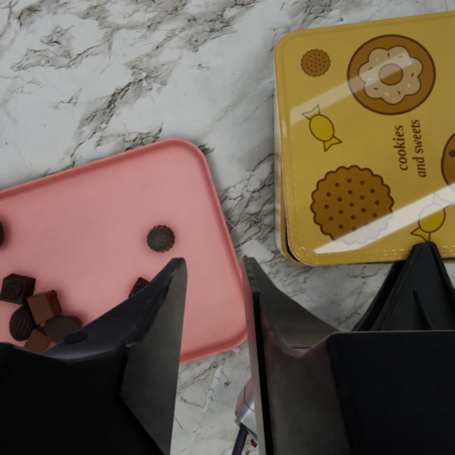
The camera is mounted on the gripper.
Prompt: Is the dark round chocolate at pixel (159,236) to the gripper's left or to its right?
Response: left

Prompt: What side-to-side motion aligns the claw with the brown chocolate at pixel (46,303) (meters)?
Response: left: 0.170

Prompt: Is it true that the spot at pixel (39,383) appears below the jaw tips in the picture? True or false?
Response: true

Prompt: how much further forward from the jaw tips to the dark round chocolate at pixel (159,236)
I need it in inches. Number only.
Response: 5.3

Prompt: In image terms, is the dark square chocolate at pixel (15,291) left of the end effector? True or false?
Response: true

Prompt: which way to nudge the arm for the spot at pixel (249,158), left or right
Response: right

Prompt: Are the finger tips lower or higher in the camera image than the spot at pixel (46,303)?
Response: higher

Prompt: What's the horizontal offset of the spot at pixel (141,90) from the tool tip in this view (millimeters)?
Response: left: 79

